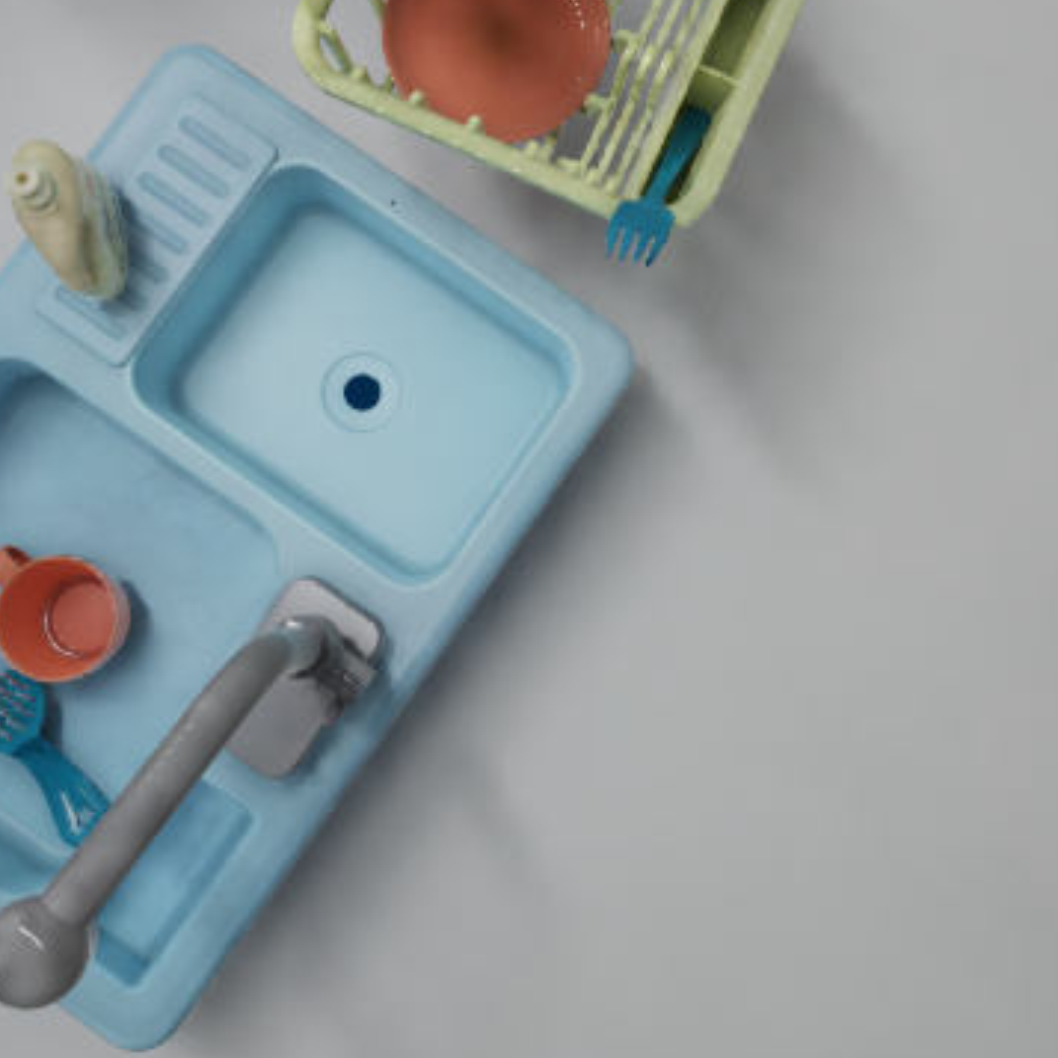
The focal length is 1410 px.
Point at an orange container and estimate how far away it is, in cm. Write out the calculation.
Position in the image: (69, 594)
Endpoints: (57, 557), (57, 680)
Size in pixels = 680 - 557 = 123 px
True size ≈ 5.8 cm
Depth = focal length × true size / size in pixels = 1410 × 5.8 / 123 = 66.5 cm
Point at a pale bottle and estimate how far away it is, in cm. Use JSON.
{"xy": [90, 244], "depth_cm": 59.3}
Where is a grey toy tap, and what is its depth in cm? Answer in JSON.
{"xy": [244, 709], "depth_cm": 47.5}
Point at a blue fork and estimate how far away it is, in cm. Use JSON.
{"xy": [635, 214], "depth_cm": 54.8}
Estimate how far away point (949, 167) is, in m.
0.75
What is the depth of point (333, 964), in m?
0.71
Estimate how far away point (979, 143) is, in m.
0.75
